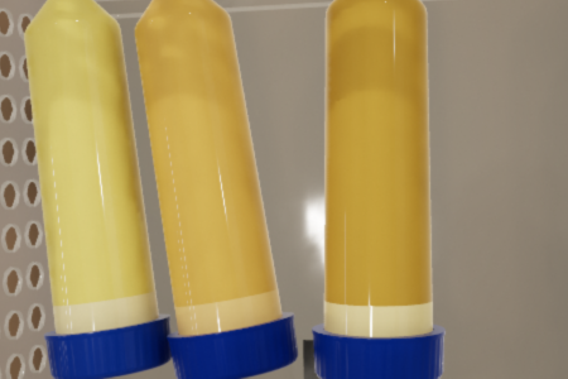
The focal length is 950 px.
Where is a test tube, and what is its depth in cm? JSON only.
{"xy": [372, 221], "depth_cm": 23.5}
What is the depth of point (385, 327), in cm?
23.3
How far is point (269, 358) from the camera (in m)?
0.241
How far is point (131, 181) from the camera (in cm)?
26.0
